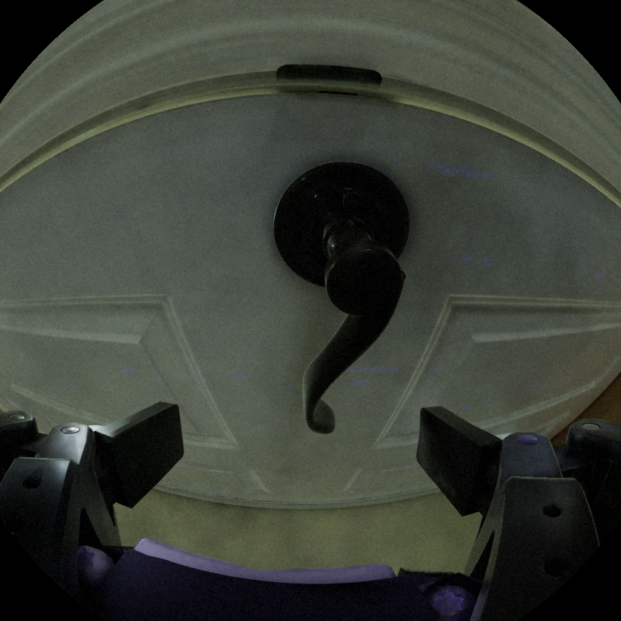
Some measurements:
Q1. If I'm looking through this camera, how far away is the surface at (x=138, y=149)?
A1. about 8.7 centimeters

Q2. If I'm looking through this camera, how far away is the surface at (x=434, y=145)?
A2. about 9.2 centimeters

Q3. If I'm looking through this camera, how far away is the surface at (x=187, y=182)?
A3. about 10.1 centimeters

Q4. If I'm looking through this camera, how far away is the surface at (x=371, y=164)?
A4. about 10.0 centimeters

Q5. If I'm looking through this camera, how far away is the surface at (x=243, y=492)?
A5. about 51.3 centimeters

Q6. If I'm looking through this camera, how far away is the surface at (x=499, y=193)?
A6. about 10.3 centimeters

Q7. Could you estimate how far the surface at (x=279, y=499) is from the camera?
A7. about 55.5 centimeters

